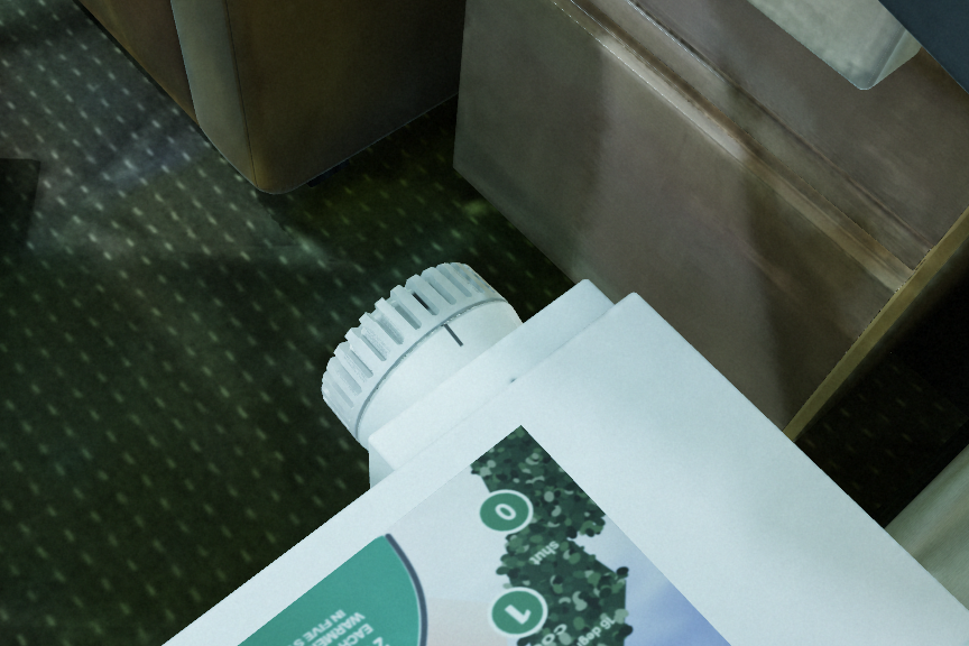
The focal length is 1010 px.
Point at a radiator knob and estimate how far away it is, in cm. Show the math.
Location: (458, 295)
Edge pixels: (329, 406), (475, 272)
Apparent span = sqrt((475 - 329)^2 + (406 - 272)^2) = 198 px
True span: about 5.7 cm
Depth = focal length * true span / apparent span = 1010 * 5.7 / 198 = 29.1 cm
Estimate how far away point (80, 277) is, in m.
0.952
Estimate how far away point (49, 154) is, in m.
1.012
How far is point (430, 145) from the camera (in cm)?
105.1
